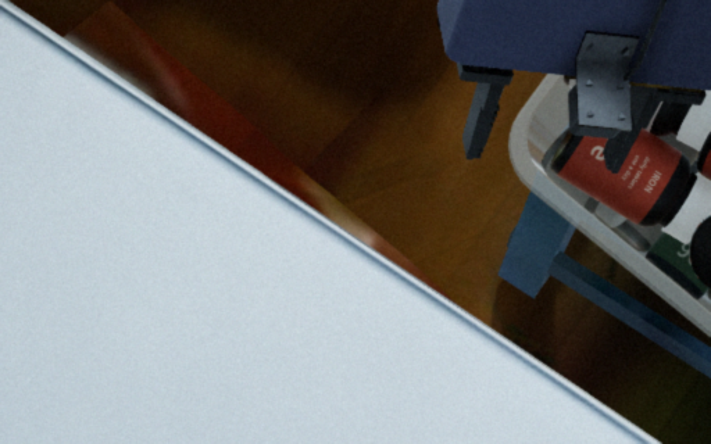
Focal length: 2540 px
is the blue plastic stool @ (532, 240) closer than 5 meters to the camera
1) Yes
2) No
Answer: 1)
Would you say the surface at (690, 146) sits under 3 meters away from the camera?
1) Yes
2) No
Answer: 1)
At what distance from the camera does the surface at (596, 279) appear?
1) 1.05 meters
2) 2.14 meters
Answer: 2)
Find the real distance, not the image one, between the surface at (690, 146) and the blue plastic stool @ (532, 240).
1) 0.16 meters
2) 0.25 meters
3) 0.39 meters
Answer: 3)
